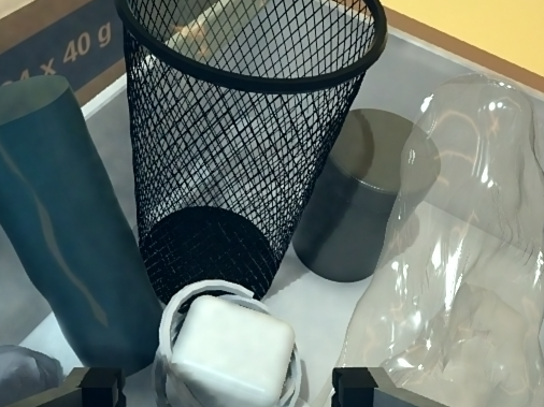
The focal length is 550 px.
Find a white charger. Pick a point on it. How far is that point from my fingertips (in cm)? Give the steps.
Where the fingertips would meet: at (228, 388), depth ≈ 16.9 cm
White charger: at (246, 364), depth ≈ 17.6 cm
Ahead = object depth − fingertip depth = 17.6 − 16.9 = 0.7 cm
Right of the fingertips ≈ 0.6 cm
Down from the fingertips ≈ -0.6 cm
Distance = √(ahead² + right² + down²) = √(0.7² + 0.6² + (-0.6)²) = 1.1 cm
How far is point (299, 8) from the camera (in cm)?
29.7
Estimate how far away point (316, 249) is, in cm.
27.8
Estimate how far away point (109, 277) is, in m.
0.185
